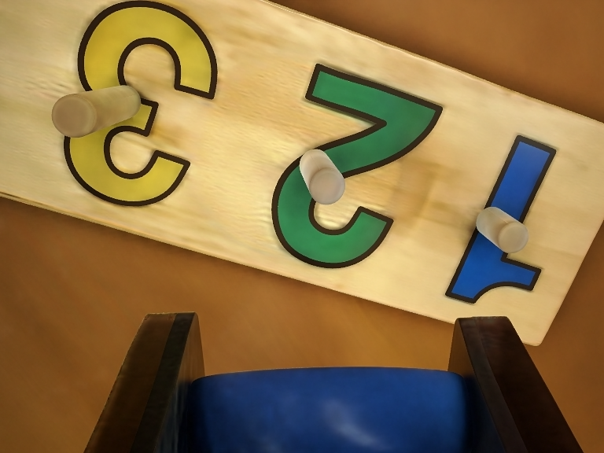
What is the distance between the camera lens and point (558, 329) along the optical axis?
0.510 feet

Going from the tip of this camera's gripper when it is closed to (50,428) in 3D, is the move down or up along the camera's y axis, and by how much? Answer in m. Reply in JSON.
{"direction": "down", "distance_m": 0.032}

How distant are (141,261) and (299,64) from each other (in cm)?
6.0

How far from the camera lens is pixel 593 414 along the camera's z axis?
0.165 meters

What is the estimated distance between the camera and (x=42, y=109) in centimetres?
11.7

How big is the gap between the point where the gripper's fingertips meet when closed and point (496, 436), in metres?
0.029

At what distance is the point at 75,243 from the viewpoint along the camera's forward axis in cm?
13.9

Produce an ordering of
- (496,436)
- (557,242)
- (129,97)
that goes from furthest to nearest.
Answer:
(557,242) > (129,97) > (496,436)

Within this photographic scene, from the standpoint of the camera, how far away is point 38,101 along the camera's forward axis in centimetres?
11.7

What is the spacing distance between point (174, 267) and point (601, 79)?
10.9 cm

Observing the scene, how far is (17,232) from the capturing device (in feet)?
0.449

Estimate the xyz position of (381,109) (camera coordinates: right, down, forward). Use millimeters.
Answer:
(17, -24, 122)

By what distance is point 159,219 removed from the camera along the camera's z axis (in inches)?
4.96

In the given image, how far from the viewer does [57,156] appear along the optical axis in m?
0.120

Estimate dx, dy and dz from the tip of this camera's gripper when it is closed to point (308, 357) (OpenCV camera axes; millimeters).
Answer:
(-2, 13, 68)

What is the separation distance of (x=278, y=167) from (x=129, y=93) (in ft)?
0.109

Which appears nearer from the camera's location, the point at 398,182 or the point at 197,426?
the point at 197,426

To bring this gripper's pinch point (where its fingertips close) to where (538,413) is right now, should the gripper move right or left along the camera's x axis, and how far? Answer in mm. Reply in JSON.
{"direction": "right", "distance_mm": 22}

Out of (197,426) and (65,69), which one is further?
(65,69)

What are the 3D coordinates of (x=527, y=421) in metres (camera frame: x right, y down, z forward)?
(0.024, 0.020, 0.062)

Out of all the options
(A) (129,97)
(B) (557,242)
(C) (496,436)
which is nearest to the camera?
(C) (496,436)

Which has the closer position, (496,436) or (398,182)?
(496,436)

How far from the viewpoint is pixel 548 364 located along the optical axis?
6.24 inches

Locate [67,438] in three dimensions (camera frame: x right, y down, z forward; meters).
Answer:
(-0.062, 0.056, 0.155)

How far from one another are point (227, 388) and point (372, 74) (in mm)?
76

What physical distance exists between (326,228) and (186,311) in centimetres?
4.3
